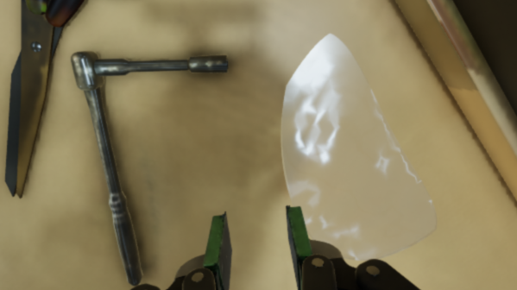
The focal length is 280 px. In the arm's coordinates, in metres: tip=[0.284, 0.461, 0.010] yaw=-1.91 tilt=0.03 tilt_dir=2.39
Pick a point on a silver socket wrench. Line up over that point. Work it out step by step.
Silver socket wrench: pixel (95, 68)
Where the gripper would land: (256, 160)
Error right in the image ≈ -0.103 m
Error up in the image ≈ 0.089 m
Image right, in the arm's axes = (cos(yaw), sin(yaw)) = (cos(-1.91), sin(-1.91)) = (-0.333, -0.943)
Image up, in the arm's axes = (-sin(yaw), cos(yaw)) = (0.943, -0.333)
Move = error right * image right + error up * image up = -0.103 * (-0.333, -0.943) + 0.089 * (0.943, -0.333) = (0.118, 0.067) m
New position = tip + move = (0.284, 0.461) + (0.118, 0.067) = (0.402, 0.528) m
Distance to move = sqrt(0.118^2 + 0.067^2) = 0.136 m
Already lined up (within 0.02 m)? 0.136 >= 0.02, so no
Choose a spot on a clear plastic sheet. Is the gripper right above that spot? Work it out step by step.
Clear plastic sheet: pixel (341, 200)
Where the gripper would land: (256, 160)
Error right in the image ≈ 0.066 m
Error up in the image ≈ -0.036 m
Image right, in the arm's axes = (cos(yaw), sin(yaw)) = (cos(-1.91), sin(-1.91)) = (-0.333, -0.943)
Image up, in the arm's axes = (-sin(yaw), cos(yaw)) = (0.943, -0.333)
Move = error right * image right + error up * image up = 0.066 * (-0.333, -0.943) + (-0.036) * (0.943, -0.333) = (-0.056, -0.050) m
New position = tip + move = (0.284, 0.461) + (-0.056, -0.050) = (0.228, 0.411) m
Distance to move = sqrt((-0.056)^2 + (-0.050)^2) = 0.075 m
Lined up (within 0.02 m)? 0.075 >= 0.02, so no
